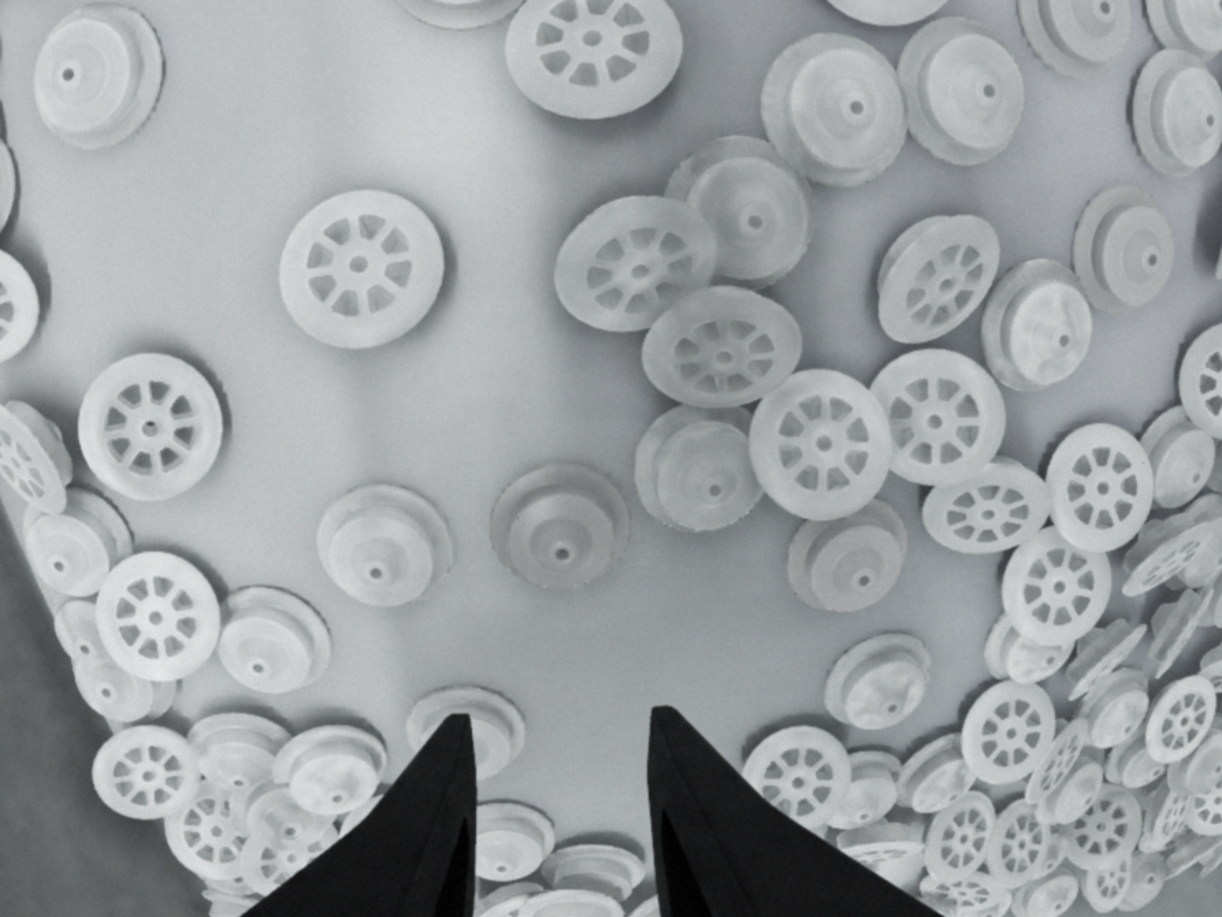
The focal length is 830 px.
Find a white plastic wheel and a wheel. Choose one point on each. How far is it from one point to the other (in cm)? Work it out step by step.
White plastic wheel: at (571, 515), depth ≈ 15.6 cm
Wheel: at (1088, 471), depth ≈ 15.2 cm
Gap across the image ≈ 11.5 cm
Depth gap = 15.6 - 15.2 = 0.4 cm
Total distance = √(gap across the image² + depth gap²) = √(11.5² + 0.4²) = 11.5 cm
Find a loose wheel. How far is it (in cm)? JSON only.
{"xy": [944, 427], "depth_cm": 14.3}
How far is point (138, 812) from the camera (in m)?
0.180
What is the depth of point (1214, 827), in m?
0.191
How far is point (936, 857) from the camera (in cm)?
19.2
